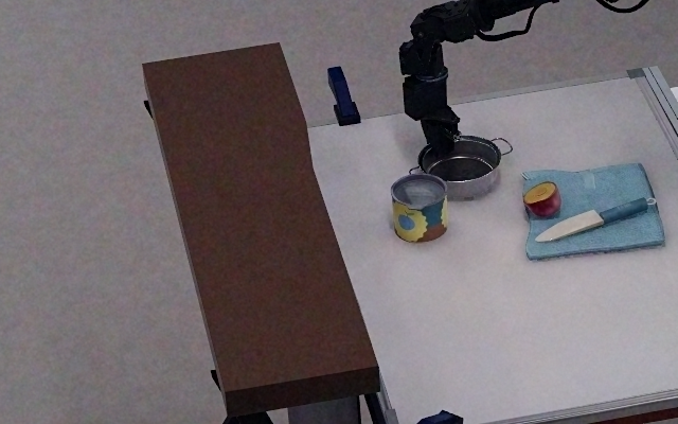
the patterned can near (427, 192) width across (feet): 0.2
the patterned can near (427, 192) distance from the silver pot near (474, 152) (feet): 0.5
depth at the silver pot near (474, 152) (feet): 10.6
